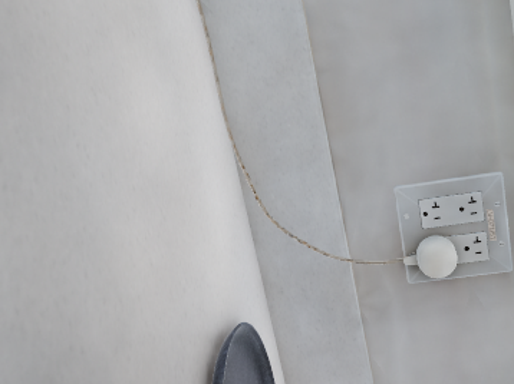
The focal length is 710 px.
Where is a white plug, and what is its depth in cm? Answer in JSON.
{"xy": [434, 265], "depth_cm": 74.9}
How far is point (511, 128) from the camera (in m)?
0.735
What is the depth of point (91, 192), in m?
0.411
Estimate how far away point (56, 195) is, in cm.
37.1
